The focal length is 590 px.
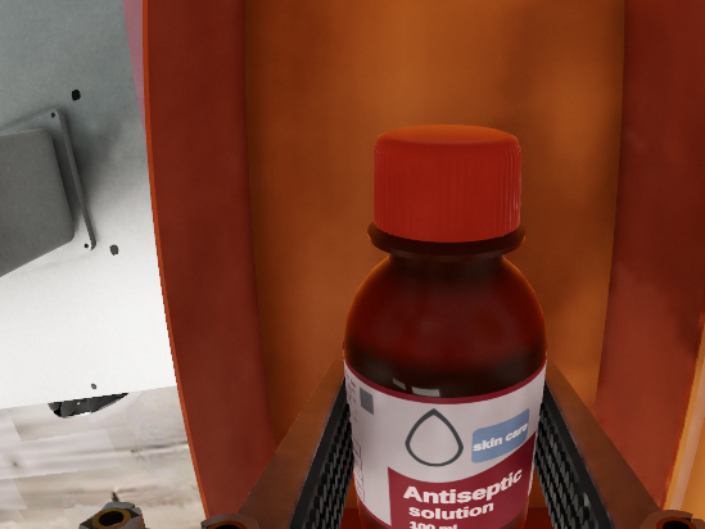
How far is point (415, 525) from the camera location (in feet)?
0.41

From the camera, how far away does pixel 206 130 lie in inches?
5.73

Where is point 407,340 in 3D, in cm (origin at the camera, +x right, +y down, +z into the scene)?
(1.1, 1.5, 11.3)

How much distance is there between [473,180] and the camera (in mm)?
105

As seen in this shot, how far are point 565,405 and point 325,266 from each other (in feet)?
0.30

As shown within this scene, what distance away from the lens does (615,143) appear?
0.17 m

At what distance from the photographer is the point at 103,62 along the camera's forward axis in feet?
2.01

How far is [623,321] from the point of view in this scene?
6.43 inches

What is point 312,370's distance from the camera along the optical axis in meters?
0.20

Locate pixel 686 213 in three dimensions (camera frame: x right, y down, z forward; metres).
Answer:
(0.075, -0.012, 0.119)

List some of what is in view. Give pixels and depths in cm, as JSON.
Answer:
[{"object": "small red bottle", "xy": [412, 389], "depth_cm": 11.3}]

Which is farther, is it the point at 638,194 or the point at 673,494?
the point at 638,194

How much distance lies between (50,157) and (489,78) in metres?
0.61

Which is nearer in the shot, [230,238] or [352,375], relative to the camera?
[352,375]

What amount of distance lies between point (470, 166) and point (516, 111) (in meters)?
0.07

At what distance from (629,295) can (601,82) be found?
6.5cm

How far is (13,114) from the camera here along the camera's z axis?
0.64 m

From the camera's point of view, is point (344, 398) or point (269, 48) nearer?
point (344, 398)
